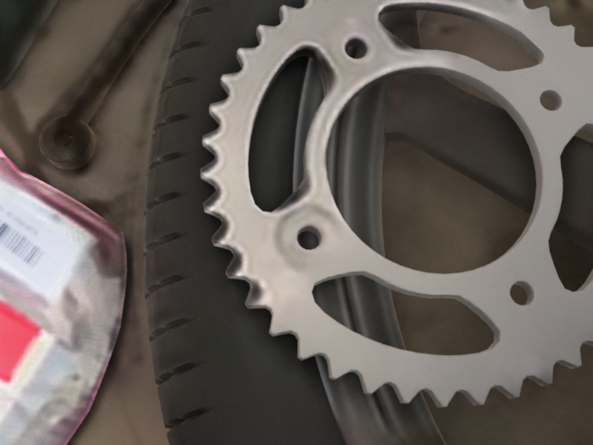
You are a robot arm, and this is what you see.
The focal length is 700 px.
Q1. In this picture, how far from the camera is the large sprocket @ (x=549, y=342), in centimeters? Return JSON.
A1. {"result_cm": 23.7}

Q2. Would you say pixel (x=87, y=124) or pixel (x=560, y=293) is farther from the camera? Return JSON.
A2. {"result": "pixel (x=87, y=124)"}

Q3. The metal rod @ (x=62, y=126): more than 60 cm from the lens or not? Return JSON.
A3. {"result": false}

